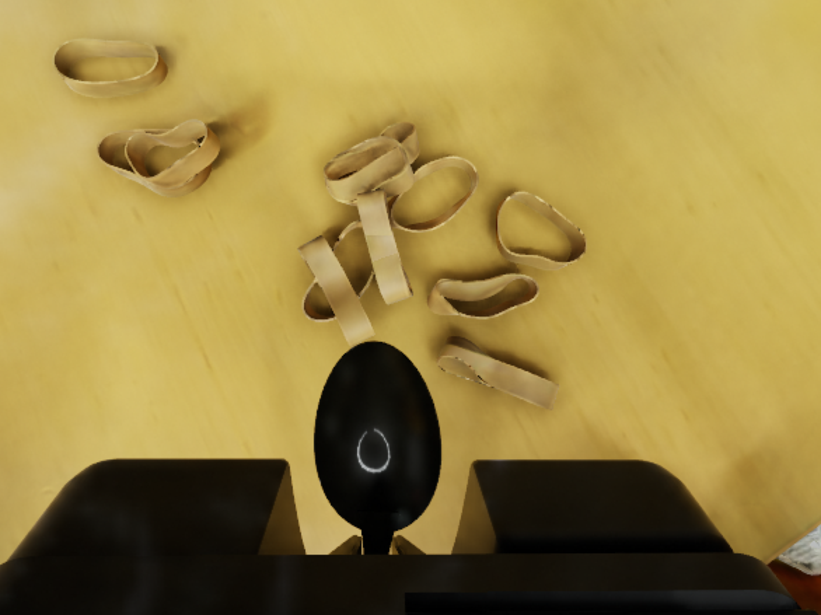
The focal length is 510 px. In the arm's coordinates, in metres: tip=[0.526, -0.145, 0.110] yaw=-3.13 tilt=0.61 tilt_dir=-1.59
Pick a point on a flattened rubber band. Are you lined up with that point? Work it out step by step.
Flattened rubber band: at (324, 275)
Where the gripper would land, going straight down: (372, 494)
Offset right in the picture ≈ -0.023 m
Offset up in the picture ≈ 0.096 m
Picture right, in the arm's axes = (cos(yaw), sin(yaw)) = (cos(-3.13), sin(-3.13)) = (-1.000, -0.012)
Picture up, in the arm's axes = (-sin(yaw), cos(yaw)) = (0.012, -1.000)
Move = offset right × picture right + offset up × picture up = -0.023 × (-1.000, -0.012) + 0.096 × (0.012, -1.000) = (0.024, -0.096) m
Goal = tip + move = (0.526, -0.145) + (0.024, -0.096) = (0.550, -0.241) m
Length of the move = √(0.024² + (-0.096)²) = 0.099 m
Lined up (within 0.02 m)? 0.099 ≥ 0.02, so no
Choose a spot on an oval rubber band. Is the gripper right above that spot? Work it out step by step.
Oval rubber band: at (423, 226)
Where the gripper would land, going straight down: (372, 494)
Offset right in the picture ≈ 0.023 m
Offset up in the picture ≈ 0.125 m
Picture right, in the arm's axes = (cos(yaw), sin(yaw)) = (cos(-3.13), sin(-3.13)) = (-1.000, -0.012)
Picture up, in the arm's axes = (-sin(yaw), cos(yaw)) = (0.012, -1.000)
Move = offset right × picture right + offset up × picture up = 0.023 × (-1.000, -0.012) + 0.125 × (0.012, -1.000) = (-0.021, -0.125) m
Goal = tip + move = (0.526, -0.145) + (-0.021, -0.125) = (0.505, -0.270) m
Length of the move = √((-0.021)² + (-0.125)²) = 0.127 m
Lined up (within 0.02 m)? 0.127 ≥ 0.02, so no
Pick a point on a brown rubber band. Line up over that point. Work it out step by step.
Brown rubber band: at (73, 46)
Where the gripper would land, going straight down: (372, 494)
Offset right in the picture ≈ -0.155 m
Offset up in the picture ≈ 0.216 m
Picture right, in the arm's axes = (cos(yaw), sin(yaw)) = (cos(-3.13), sin(-3.13)) = (-1.000, -0.012)
Picture up, in the arm's axes = (-sin(yaw), cos(yaw)) = (0.012, -1.000)
Move = offset right × picture right + offset up × picture up = -0.155 × (-1.000, -0.012) + 0.216 × (0.012, -1.000) = (0.158, -0.214) m
Goal = tip + move = (0.526, -0.145) + (0.158, -0.214) = (0.684, -0.359) m
Length of the move = √(0.158² + (-0.214)²) = 0.266 m
Lined up before moving (within 0.02 m)? 0.266 ≥ 0.02, so no
